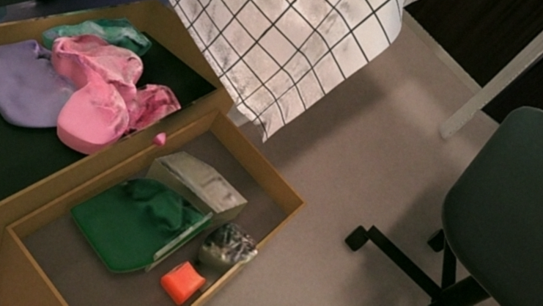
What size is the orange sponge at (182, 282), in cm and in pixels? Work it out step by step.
Real span ≈ 4.3 cm
Edge pixels: (171, 270), (192, 293)
Apparent span = √((192 − 171)² + (293 − 270)²) = 31 px
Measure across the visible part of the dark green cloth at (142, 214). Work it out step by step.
Real span ≈ 14.5 cm
Edge pixels: (93, 249), (177, 191)
Apparent span = √((177 − 93)² + (249 − 191)²) = 102 px
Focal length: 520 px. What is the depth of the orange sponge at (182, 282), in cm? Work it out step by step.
Depth = focal length × real span ÷ apparent span = 520 × 4.3 ÷ 31 = 72.1 cm
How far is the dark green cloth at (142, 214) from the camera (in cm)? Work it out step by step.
Depth = focal length × real span ÷ apparent span = 520 × 14.5 ÷ 102 = 73.9 cm
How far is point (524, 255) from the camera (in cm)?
74.5
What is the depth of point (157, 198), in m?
0.76
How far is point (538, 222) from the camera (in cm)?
80.8
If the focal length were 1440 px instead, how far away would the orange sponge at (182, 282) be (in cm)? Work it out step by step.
Depth = focal length × real span ÷ apparent span = 1440 × 4.3 ÷ 31 = 199.7 cm
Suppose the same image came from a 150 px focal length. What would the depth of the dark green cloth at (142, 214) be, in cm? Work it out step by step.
Depth = focal length × real span ÷ apparent span = 150 × 14.5 ÷ 102 = 21.3 cm
